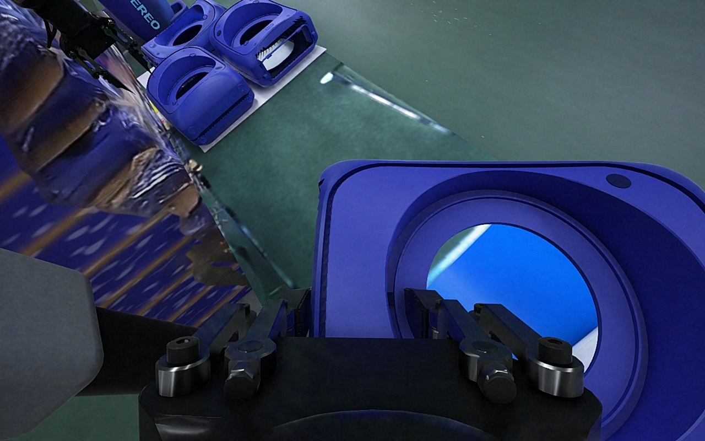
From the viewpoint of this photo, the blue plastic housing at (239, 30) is 28.6 in away.
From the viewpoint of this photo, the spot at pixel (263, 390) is 2.5 in away.
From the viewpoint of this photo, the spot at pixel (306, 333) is 5.5 in away.
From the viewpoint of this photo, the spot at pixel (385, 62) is 25.4 in away.
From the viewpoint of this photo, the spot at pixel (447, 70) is 22.9 in away.
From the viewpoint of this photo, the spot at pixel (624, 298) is 6.5 in away.
